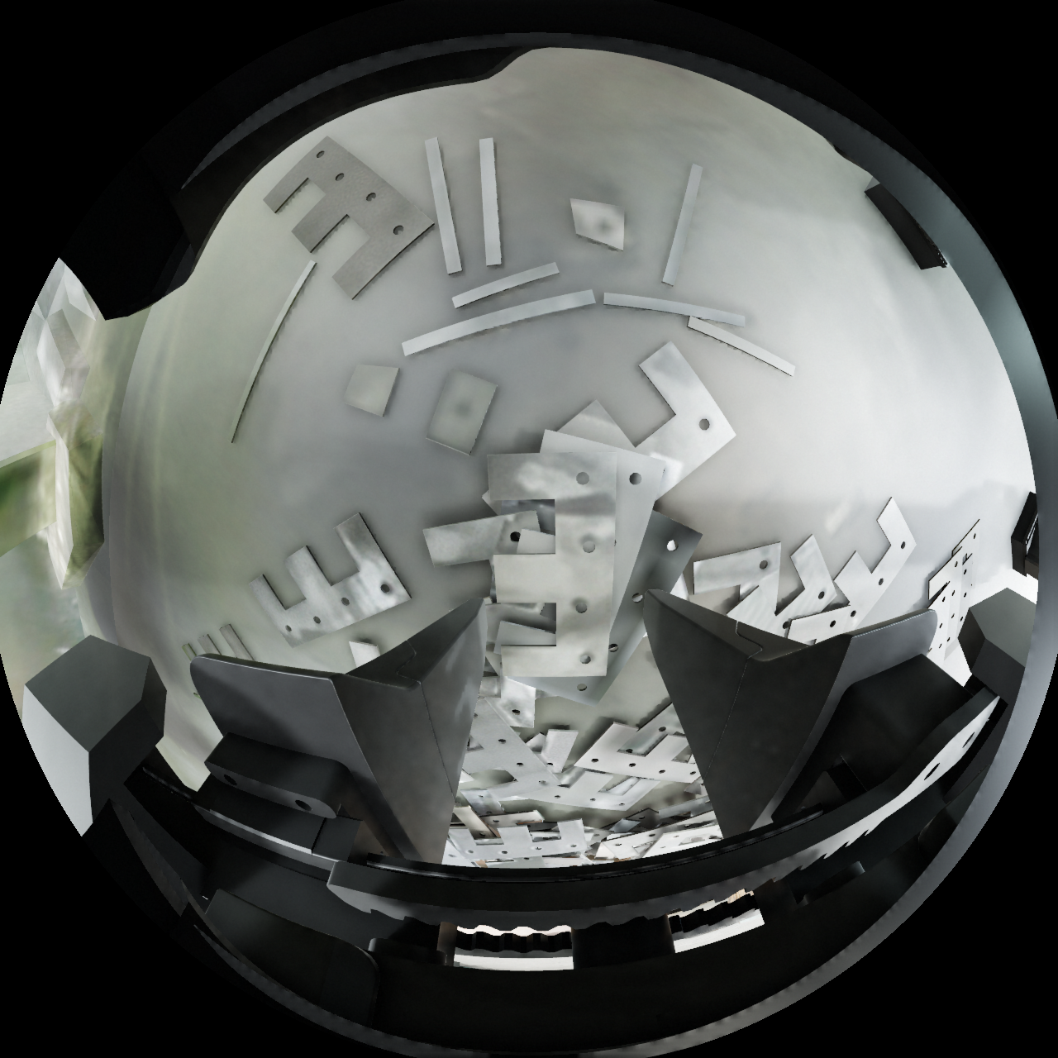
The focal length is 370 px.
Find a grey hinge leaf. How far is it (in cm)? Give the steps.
Position in the image: (569, 581)
Opposite edges: (494, 564), (614, 564)
Apparent size = 614 − 494 = 120 px
Real size ≈ 4.9 cm
Distance from the camera = focal length × real size ÷ apparent size = 370 × 4.9 ÷ 120 = 15.1 cm
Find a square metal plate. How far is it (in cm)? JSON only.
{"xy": [371, 378], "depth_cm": 14.1}
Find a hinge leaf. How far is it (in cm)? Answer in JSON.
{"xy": [630, 540], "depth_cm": 14.8}
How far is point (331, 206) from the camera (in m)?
0.11
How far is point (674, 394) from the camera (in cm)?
13.7
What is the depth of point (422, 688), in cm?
5.8
